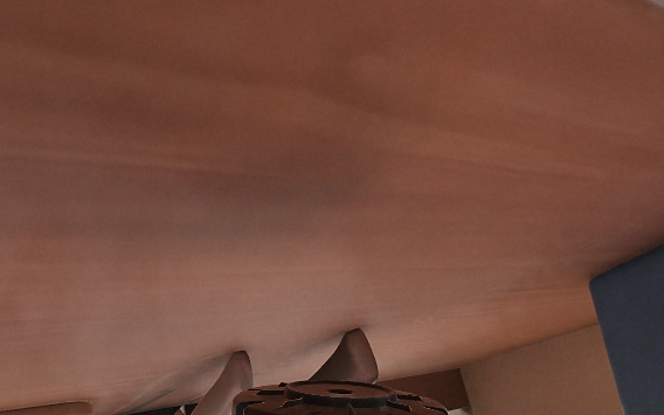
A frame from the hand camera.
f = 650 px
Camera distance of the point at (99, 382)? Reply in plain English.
It's about 38.0 cm away.
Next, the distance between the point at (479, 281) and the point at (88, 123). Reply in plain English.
The distance is about 27.0 cm.
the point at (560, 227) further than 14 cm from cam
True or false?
true
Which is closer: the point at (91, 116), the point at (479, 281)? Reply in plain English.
Going with the point at (91, 116).
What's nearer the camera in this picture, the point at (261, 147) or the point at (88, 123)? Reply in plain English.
Closer: the point at (88, 123)
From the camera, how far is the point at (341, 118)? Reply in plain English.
About 14.7 cm.
